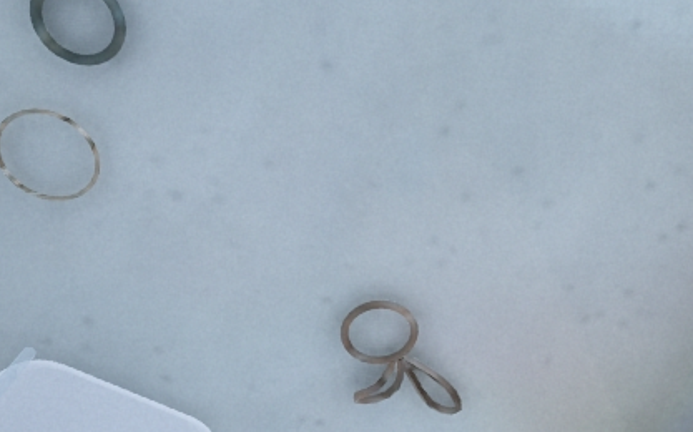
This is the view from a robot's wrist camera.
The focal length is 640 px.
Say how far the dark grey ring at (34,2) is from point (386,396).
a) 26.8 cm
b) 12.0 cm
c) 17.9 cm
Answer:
b) 12.0 cm
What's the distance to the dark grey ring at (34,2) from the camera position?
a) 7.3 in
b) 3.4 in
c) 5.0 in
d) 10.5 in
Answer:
c) 5.0 in
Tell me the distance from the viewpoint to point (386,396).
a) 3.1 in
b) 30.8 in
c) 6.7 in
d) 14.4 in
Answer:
c) 6.7 in
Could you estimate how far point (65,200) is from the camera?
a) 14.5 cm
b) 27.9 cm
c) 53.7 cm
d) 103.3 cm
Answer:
a) 14.5 cm
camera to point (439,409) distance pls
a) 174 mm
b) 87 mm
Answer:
a) 174 mm
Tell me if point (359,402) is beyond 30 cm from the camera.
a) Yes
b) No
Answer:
b) No
